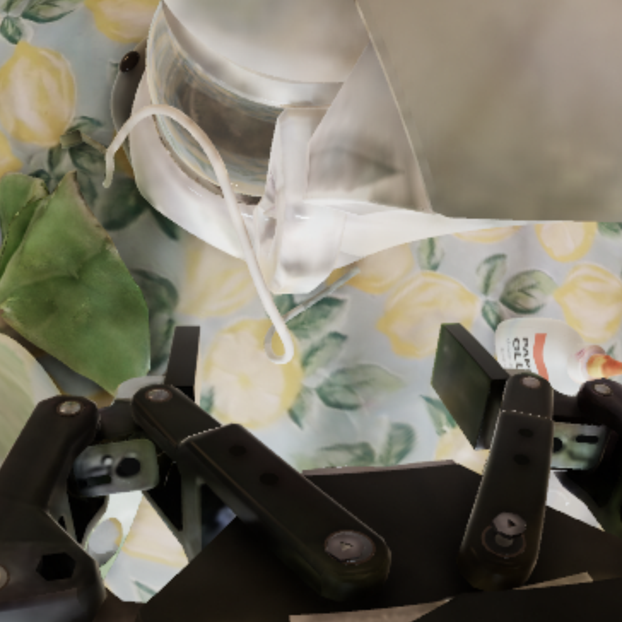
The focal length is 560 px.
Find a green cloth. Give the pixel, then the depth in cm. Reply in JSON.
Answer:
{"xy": [98, 334], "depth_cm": 35.4}

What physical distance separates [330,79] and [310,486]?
14.3cm

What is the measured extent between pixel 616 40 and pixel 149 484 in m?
0.143

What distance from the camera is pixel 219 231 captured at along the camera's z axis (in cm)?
35.0

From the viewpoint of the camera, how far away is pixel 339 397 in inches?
16.00

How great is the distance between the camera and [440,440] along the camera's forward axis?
1.383 feet

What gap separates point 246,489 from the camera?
0.277ft

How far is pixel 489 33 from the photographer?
10.0cm

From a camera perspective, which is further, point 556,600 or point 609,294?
point 609,294

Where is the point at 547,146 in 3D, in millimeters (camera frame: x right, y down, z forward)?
(49, -32, 105)

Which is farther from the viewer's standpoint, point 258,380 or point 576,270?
point 576,270

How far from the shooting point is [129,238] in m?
0.379

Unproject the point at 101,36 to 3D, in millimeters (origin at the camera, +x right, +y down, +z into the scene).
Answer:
(-158, -213, 376)

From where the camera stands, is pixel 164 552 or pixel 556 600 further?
pixel 164 552

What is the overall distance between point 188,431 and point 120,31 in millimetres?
385

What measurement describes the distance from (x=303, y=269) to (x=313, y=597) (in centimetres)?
17.1

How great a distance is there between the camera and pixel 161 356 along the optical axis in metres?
0.383

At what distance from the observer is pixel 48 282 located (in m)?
0.335
